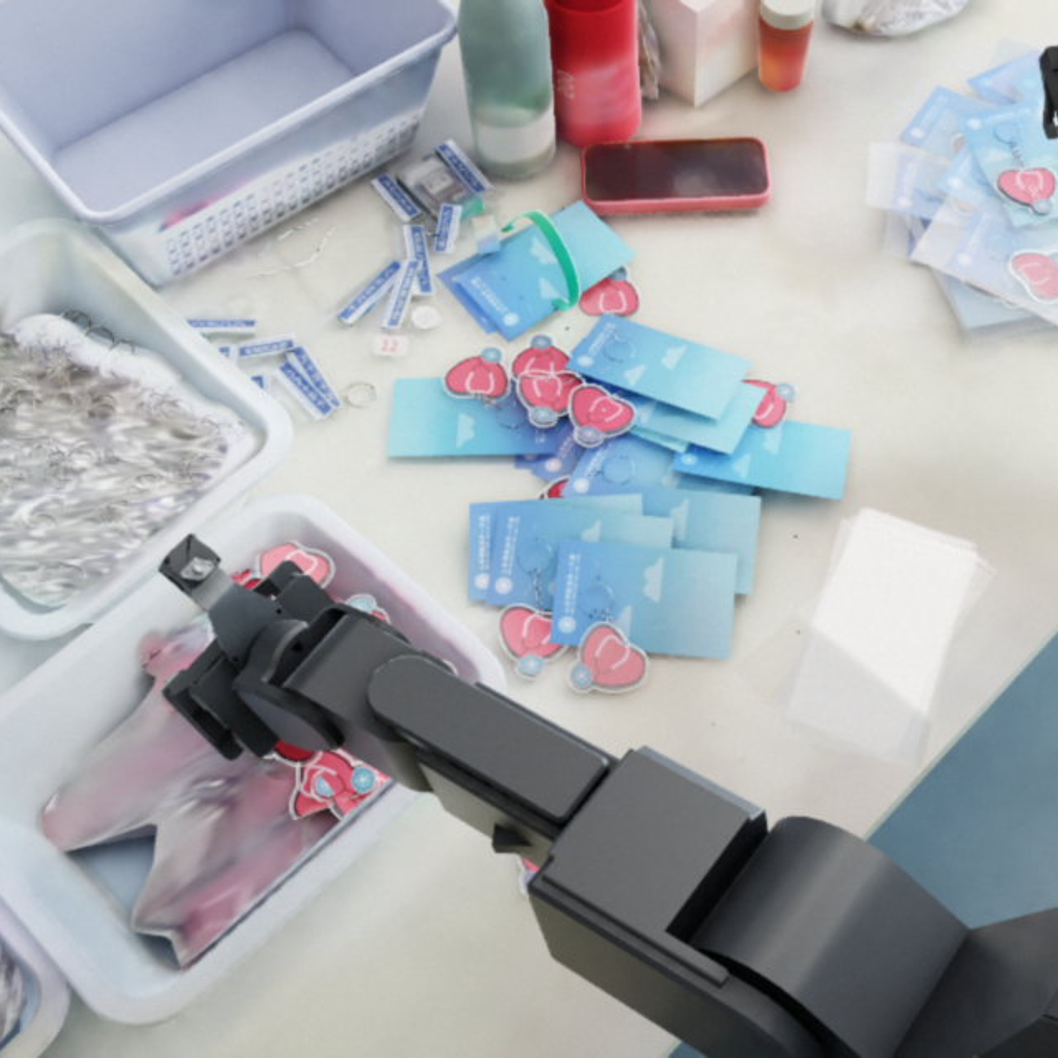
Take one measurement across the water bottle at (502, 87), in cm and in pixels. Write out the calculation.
Actual size ≈ 7.4 cm
Endpoints: (464, 90), (551, 84)
Size in pixels = sqrt((551 - 464)^2 + (90 - 84)^2) = 87 px
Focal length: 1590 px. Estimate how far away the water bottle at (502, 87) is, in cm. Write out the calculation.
Depth = focal length * actual size / size in pixels = 1590 * 7.4 / 87 = 135.2 cm
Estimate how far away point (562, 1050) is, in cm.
101.7
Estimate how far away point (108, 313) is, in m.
1.265
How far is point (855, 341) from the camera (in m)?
1.321
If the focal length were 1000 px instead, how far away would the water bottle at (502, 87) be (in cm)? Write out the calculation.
Depth = focal length * actual size / size in pixels = 1000 * 7.4 / 87 = 85.1 cm
